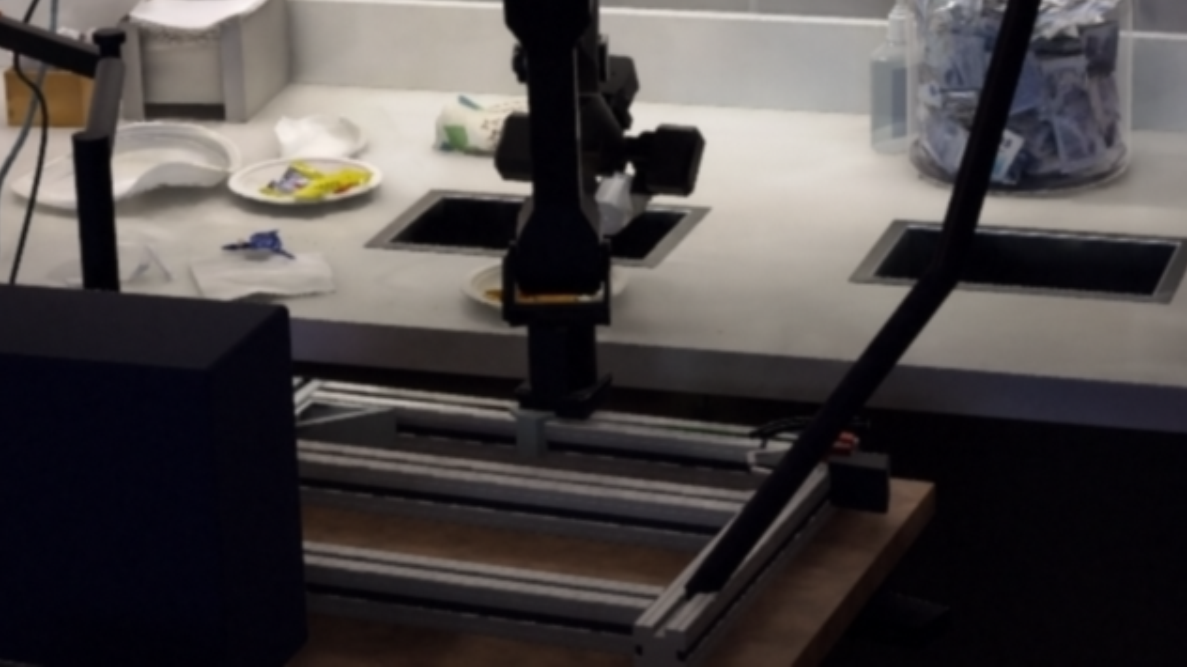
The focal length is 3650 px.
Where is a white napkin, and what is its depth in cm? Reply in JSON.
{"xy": [288, 277], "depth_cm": 335.7}
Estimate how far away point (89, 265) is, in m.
2.745
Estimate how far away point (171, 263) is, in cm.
343.0
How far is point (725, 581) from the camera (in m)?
2.650
